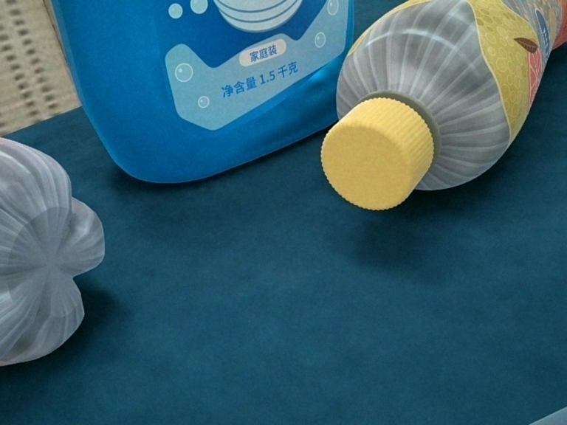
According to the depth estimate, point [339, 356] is 16.0 cm from the camera.
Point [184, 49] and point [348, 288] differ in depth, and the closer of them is point [348, 288].
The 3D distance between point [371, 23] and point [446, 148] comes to 26.6 cm.
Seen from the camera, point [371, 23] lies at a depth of 43.2 cm.
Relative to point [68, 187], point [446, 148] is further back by 2.9 cm.
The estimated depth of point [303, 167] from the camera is 25.6 cm.
